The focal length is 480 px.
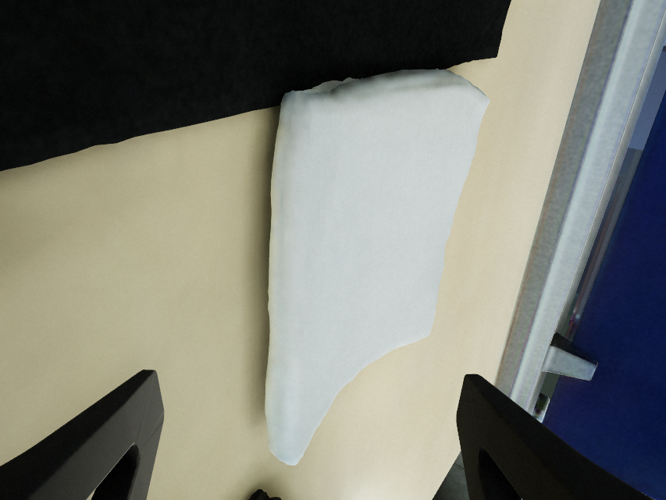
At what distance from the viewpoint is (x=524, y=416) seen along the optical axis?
0.083 metres

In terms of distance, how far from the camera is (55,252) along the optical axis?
0.383 ft

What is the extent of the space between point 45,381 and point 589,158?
2.105 ft

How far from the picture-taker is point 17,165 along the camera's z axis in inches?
3.90

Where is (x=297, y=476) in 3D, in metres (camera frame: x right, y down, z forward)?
(-0.021, 0.132, 0.279)

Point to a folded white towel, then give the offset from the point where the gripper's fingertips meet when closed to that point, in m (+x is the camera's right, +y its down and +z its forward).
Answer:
(389, 183), offset (0.031, -0.062, 0.117)

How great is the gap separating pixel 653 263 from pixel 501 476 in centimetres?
67.5

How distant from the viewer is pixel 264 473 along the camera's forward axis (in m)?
0.243

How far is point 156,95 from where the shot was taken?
0.403 ft

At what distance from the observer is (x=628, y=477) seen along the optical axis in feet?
2.533

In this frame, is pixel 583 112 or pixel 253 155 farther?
pixel 583 112

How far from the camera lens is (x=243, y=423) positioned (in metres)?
0.212

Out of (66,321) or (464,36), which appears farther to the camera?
(464,36)

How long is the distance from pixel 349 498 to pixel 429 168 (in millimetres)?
267

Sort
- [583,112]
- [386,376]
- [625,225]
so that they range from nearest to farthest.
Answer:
[386,376]
[583,112]
[625,225]

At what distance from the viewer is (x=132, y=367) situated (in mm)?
149

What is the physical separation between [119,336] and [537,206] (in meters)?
0.599

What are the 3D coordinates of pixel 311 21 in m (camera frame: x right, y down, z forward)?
(-0.007, -0.077, 0.162)
